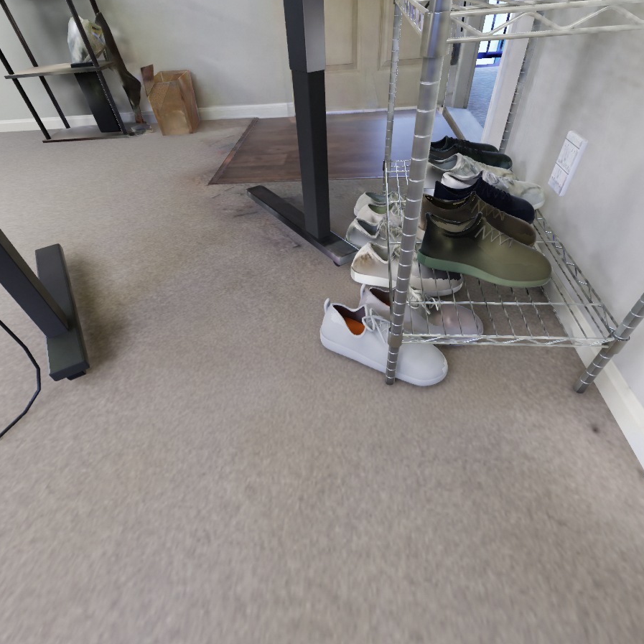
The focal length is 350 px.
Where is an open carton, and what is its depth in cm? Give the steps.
Pixel: (172, 120)
Opposite edges: (164, 71), (178, 134)
Apparent span = sqrt((178 - 164)^2 + (134 - 71)^2) = 65 px
Physical span ≈ 41.8 cm
Depth = focal length * physical span / apparent span = 350 * 41.8 / 65 = 225.1 cm
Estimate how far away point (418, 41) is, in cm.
187.6
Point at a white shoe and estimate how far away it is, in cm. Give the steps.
Pixel: (347, 324)
Opposite edges: (351, 358), (360, 306)
Apparent span = sqrt((360 - 351)^2 + (358 - 306)^2) = 53 px
Physical span ≈ 12.5 cm
Depth = focal length * physical span / apparent span = 350 * 12.5 / 53 = 82.5 cm
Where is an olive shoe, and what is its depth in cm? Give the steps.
Pixel: (442, 245)
Opposite edges: (425, 232), (550, 263)
Apparent span = sqrt((550 - 425)^2 + (263 - 232)^2) = 129 px
Physical span ≈ 25.3 cm
Depth = focal length * physical span / apparent span = 350 * 25.3 / 129 = 68.6 cm
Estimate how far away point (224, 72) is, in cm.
222.9
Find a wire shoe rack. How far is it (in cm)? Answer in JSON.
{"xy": [432, 38], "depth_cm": 34.7}
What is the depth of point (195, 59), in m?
2.192
